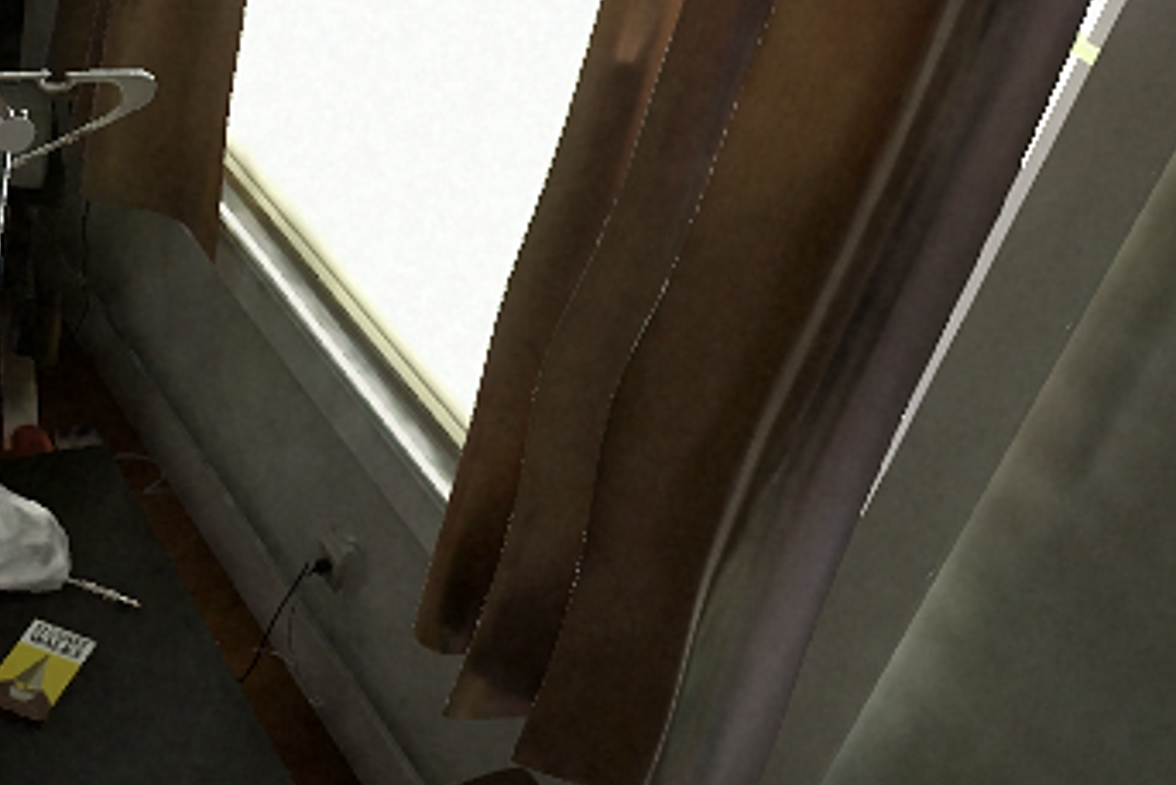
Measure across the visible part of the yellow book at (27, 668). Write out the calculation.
Physical size ≈ 10.7 cm
Edge pixels: (8, 654), (64, 694)
Size in the image = sqrt((64 - 8)^2 + (694 - 654)^2) = 69 px
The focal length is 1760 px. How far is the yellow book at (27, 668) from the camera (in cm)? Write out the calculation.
Depth = focal length * physical size / size in the image = 1760 * 10.7 / 69 = 272.9 cm
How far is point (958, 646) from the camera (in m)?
1.976
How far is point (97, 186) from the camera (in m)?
3.186
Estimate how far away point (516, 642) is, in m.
2.259
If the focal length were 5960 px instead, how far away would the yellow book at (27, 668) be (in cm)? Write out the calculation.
Depth = focal length * physical size / size in the image = 5960 * 10.7 / 69 = 924.2 cm
